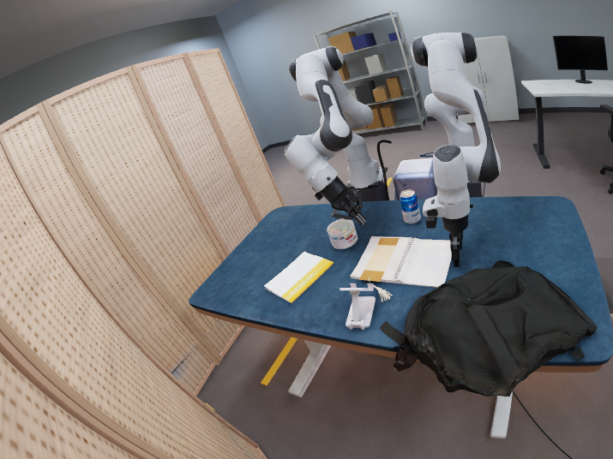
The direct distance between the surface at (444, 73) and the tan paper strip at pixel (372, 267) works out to 0.615 m.
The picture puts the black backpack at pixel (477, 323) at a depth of 0.608 m.
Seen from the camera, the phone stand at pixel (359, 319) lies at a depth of 0.782 m.
